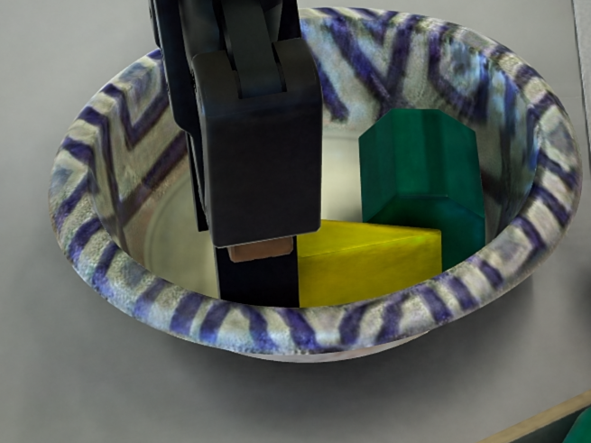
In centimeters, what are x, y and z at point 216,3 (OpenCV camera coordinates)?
(-1.8, -5.1, 48.4)

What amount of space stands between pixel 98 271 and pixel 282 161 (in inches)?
3.74

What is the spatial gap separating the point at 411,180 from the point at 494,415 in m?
0.070

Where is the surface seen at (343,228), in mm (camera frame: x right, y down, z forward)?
(13, 2, 581)

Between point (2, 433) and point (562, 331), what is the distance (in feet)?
0.524

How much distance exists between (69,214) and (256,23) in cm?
12.1

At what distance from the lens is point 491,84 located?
619 mm

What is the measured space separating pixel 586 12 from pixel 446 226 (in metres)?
0.143

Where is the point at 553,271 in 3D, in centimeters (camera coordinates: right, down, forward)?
(7.5, 1.4, 60.9)

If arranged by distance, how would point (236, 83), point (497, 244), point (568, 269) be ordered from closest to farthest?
point (236, 83) → point (497, 244) → point (568, 269)

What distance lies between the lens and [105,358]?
1.946 feet

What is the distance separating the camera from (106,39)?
71.0cm

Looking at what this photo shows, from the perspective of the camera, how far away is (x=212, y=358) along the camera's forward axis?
59.0 centimetres

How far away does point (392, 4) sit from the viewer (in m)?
0.715

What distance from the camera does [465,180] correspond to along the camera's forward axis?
0.593 meters

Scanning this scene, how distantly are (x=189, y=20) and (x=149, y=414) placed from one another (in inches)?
5.05

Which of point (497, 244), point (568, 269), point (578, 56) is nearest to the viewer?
point (497, 244)

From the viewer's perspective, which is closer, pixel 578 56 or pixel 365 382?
pixel 365 382

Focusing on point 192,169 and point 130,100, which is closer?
point 192,169

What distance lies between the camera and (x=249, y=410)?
1.885 ft

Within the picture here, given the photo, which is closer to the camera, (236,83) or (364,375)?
(236,83)

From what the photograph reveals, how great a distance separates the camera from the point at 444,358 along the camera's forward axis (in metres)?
0.585

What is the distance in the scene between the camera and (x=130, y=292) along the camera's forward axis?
555 millimetres
